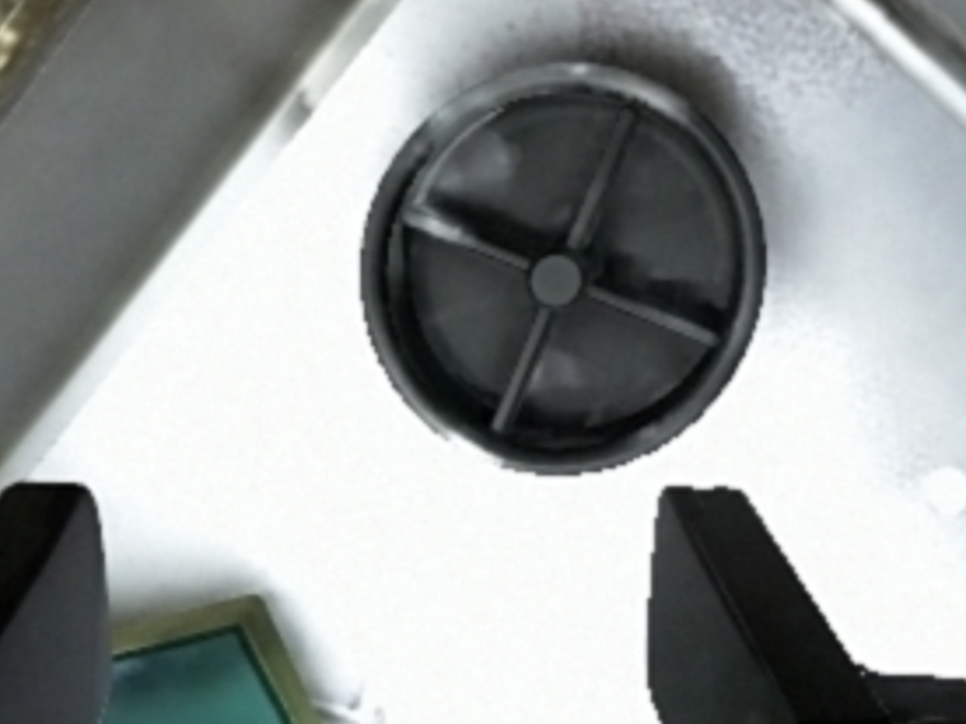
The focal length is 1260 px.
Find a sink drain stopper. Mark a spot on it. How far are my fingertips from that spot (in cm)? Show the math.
Where the fingertips would meet: at (378, 553), depth ≈ 11.9 cm
Sink drain stopper: at (544, 232), depth ≈ 28.2 cm
Forward = object depth − fingertip depth = 28.2 − 11.9 = 16.3 cm
Right of the fingertips ≈ 3.5 cm
Down from the fingertips ≈ -5.9 cm
Straight-line distance = √(forward² + right² + down²) = √(16.3² + 3.5² + (-5.9)²) = 17.7 cm
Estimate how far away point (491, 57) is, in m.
0.282
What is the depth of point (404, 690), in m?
0.341
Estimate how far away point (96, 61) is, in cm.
18.5
